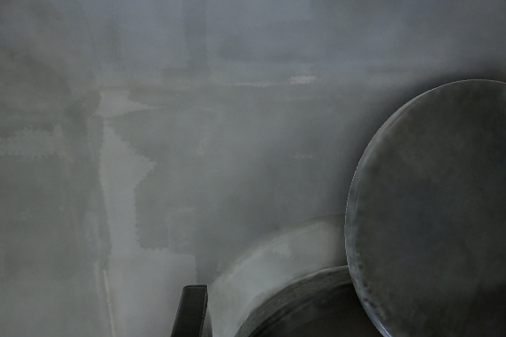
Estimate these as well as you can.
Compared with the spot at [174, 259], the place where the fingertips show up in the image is lower.
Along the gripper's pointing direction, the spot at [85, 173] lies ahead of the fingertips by 0.5 cm.
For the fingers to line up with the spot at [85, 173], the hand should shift 7.9 cm to the left.
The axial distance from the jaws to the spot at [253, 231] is 0.7 cm.
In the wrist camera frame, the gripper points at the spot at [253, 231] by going up.
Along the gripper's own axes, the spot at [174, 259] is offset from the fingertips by 5.5 cm to the left, 0.9 cm up and 0.7 cm forward.
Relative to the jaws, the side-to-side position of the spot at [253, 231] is 3.1 cm to the left.
